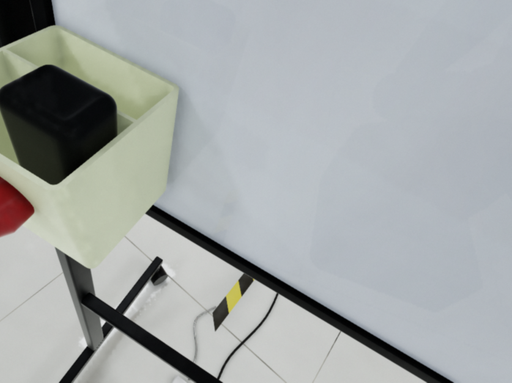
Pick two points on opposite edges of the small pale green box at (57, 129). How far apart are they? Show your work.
Real size ≈ 14.2 cm
Edge pixels: (14, 41), (114, 247)
Apparent size = √((114 - 14)² + (247 - 41)²) = 229 px
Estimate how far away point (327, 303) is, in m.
0.29
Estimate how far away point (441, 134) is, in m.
0.16
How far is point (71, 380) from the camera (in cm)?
86.8
